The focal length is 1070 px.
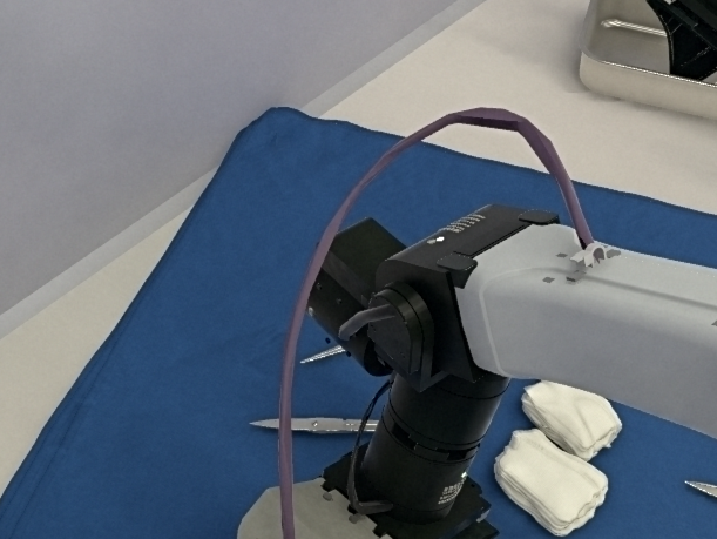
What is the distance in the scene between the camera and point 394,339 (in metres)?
0.505

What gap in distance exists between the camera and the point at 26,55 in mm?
747

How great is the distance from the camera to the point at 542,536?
28.60 inches

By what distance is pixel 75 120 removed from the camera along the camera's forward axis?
81.7 cm

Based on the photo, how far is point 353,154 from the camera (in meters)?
0.993

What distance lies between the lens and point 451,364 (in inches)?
19.73

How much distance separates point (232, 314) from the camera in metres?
0.852

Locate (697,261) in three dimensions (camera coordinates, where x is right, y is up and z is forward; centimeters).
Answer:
(29.3, 0.7, 91.9)

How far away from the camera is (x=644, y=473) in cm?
76.5

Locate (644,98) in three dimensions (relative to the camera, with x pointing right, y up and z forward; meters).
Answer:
(0.286, 0.171, 1.065)

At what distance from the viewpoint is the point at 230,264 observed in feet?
2.920

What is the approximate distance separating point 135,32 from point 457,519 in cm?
45.0

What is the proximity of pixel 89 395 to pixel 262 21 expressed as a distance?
0.365m

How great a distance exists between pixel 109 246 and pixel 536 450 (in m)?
0.406

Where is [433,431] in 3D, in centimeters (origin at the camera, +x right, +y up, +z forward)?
(3.9, -8.5, 55.9)

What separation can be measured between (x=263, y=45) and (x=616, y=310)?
0.622 m
